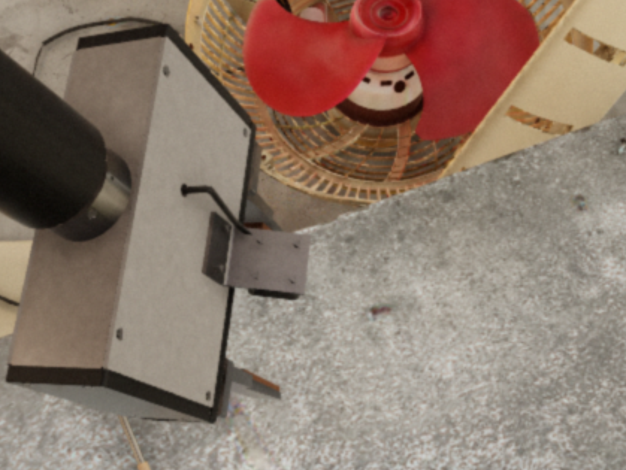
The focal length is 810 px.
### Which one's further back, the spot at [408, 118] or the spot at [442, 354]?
The spot at [408, 118], by depth.

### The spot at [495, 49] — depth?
796 millimetres.

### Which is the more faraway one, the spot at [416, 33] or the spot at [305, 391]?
It would be the spot at [416, 33].

